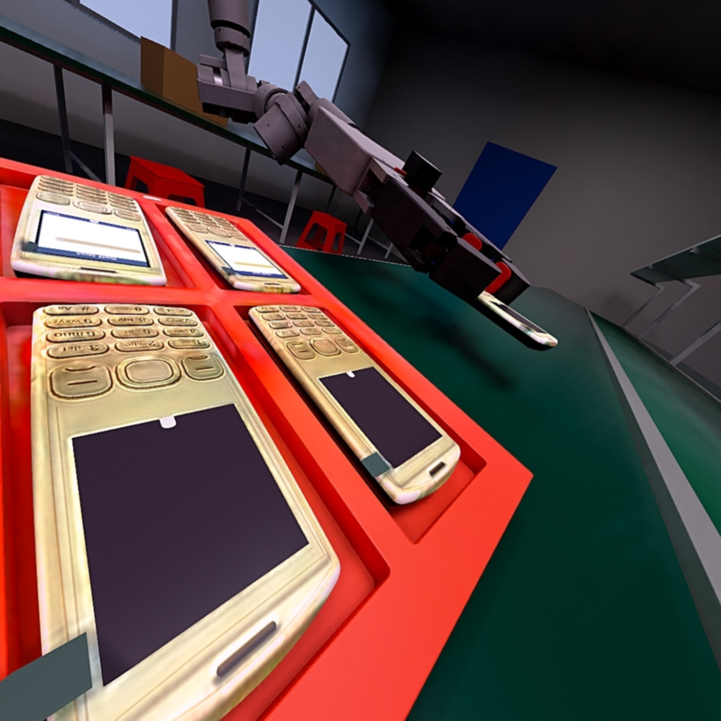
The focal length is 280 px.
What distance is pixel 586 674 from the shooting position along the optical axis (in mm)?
102

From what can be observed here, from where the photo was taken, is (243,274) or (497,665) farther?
(243,274)

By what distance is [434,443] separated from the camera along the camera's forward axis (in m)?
0.129

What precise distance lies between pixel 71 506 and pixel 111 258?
130mm

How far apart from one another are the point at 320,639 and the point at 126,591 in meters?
0.047

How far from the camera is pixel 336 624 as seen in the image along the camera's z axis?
7.5 cm

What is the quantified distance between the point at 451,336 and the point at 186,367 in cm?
30.8

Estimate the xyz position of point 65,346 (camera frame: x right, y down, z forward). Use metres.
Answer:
(-0.096, -0.004, 0.091)

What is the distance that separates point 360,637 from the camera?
6.6cm

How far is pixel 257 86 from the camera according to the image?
1.997 ft

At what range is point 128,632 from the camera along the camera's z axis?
0.167 ft

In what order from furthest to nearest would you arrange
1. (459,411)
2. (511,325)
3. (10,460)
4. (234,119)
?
(234,119) > (511,325) > (459,411) > (10,460)

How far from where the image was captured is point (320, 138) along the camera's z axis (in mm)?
321

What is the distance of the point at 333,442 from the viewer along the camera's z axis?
0.359 feet

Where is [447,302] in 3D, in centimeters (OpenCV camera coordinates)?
(15.5, -10.3, 49.6)

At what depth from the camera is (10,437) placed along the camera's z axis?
3.04 inches

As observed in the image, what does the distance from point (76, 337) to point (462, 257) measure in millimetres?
249

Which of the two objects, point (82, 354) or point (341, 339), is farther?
point (341, 339)

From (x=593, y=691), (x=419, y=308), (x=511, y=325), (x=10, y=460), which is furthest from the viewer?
(x=419, y=308)

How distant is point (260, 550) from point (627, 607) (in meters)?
0.179

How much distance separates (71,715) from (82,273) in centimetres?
14.7

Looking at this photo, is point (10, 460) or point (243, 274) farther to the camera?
point (243, 274)

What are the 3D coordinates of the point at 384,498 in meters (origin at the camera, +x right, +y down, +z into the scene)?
(0.009, 0.052, 0.105)
